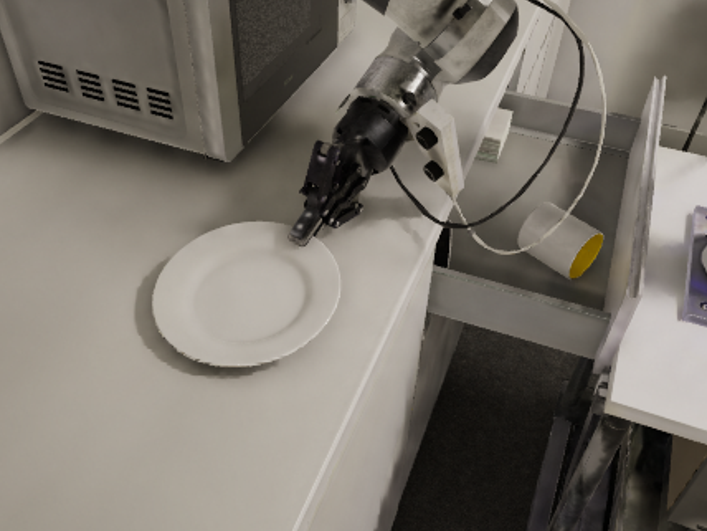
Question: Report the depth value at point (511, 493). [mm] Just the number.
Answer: 1547

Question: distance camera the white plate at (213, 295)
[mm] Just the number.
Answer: 708

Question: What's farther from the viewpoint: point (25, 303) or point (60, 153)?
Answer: point (60, 153)

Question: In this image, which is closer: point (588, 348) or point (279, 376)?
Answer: point (279, 376)

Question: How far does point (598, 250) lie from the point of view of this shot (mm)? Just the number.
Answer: 1048

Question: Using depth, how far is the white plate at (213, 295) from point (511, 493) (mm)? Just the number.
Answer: 1091

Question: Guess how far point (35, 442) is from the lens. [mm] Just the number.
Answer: 584

